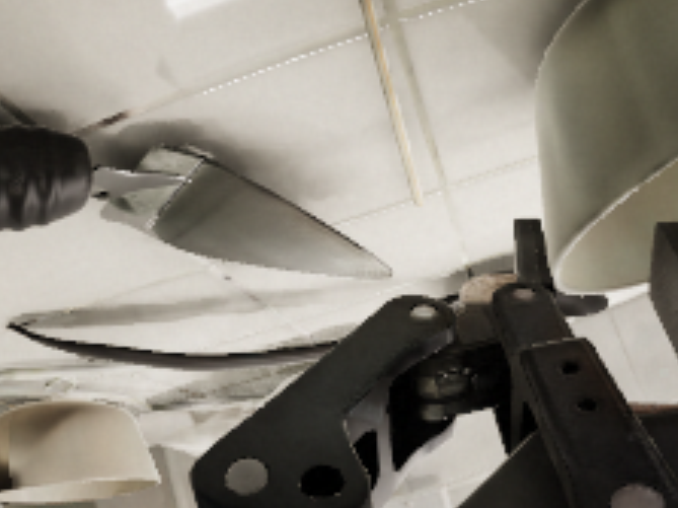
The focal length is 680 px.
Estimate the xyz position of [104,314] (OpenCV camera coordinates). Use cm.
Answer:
(-11.4, 3.1, 31.8)

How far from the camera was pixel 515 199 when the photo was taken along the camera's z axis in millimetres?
302

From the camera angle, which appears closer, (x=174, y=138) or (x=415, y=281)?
(x=174, y=138)

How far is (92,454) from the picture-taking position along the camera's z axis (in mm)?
413

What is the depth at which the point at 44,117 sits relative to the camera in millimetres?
176

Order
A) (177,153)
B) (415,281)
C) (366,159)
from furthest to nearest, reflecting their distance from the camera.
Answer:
(415,281) → (366,159) → (177,153)

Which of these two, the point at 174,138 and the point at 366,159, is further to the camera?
the point at 366,159

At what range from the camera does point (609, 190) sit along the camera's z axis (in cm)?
14.3

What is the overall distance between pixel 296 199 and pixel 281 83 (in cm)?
7.2

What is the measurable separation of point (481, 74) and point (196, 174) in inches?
3.69

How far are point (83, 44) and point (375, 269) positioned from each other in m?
0.140

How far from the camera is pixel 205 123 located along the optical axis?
0.644 feet

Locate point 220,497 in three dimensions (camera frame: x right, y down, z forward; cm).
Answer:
(-1.6, 3.0, 8.1)

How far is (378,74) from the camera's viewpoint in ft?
0.617

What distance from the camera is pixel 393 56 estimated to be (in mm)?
186

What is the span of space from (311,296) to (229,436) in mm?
266

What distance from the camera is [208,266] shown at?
0.961ft
